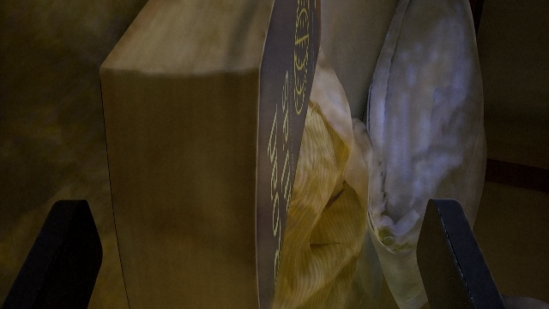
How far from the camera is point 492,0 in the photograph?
3.181 feet

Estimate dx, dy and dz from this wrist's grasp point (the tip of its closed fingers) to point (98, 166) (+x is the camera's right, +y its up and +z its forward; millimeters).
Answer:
(-46, 8, 8)

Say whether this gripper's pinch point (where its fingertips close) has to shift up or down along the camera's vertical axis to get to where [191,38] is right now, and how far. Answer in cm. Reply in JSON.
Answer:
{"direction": "up", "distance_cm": 3.2}

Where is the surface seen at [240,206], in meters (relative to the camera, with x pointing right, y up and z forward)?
(-0.007, -0.010, 0.098)

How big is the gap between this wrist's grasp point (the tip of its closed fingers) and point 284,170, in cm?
2.5

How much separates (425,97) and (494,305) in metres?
0.633

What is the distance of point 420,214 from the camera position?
656 millimetres

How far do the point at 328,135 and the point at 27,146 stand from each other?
0.825 ft

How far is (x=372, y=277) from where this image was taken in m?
1.114

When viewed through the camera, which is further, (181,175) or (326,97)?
(326,97)

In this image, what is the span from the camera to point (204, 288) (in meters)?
0.117

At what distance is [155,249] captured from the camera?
11.0 centimetres

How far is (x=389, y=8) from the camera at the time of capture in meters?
0.710

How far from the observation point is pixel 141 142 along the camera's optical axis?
0.092 m

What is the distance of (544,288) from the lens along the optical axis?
4.393 feet

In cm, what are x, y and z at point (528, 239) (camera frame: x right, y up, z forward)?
(70.1, -23.5, 139.2)

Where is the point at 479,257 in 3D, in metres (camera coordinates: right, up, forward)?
(0.042, -0.021, 0.104)

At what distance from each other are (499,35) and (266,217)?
1.083 m

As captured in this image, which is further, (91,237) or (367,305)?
(367,305)

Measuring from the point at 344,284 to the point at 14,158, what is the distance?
396mm

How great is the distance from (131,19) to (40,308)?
0.063 meters

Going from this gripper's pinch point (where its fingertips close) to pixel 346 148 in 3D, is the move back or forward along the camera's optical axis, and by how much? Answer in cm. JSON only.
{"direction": "forward", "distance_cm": 26.4}

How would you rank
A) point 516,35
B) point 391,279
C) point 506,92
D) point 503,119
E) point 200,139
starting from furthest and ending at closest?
point 503,119 → point 506,92 → point 516,35 → point 391,279 → point 200,139

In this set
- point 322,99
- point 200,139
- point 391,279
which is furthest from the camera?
point 391,279

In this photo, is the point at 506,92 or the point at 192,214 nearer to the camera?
the point at 192,214

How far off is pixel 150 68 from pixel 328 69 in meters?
0.326

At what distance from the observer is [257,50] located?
8.4 centimetres
